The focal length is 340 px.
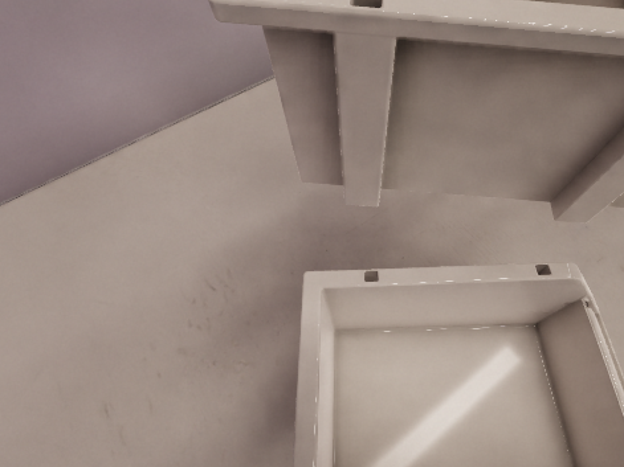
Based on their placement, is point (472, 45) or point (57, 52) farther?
point (57, 52)

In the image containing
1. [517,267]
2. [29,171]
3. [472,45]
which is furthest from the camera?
[29,171]

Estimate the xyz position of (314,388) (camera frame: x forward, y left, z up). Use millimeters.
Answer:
(147, -3, -67)

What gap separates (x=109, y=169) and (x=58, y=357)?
0.21m

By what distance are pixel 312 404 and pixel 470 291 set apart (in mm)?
98

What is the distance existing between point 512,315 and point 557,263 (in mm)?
58

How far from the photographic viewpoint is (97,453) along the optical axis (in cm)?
30.4

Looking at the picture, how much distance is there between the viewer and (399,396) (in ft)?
0.68

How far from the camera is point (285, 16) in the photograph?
80 millimetres

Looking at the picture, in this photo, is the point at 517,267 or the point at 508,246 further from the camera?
the point at 508,246

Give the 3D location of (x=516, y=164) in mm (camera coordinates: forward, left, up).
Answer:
(117, -77, 26)

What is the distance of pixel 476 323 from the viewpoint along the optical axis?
216 millimetres

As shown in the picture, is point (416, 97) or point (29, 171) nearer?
point (416, 97)

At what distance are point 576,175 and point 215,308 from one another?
0.31 metres

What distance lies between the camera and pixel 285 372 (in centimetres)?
30.5

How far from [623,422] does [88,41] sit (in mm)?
550

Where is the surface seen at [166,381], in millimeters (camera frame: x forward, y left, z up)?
(321, 120, -130)

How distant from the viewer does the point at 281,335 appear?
1.056 feet

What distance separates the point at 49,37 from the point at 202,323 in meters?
0.32

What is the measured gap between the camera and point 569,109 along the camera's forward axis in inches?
3.65

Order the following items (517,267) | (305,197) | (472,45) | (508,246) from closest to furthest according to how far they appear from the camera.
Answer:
(472,45)
(517,267)
(508,246)
(305,197)

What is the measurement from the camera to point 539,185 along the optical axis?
0.12m

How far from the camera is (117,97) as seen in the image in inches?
18.38
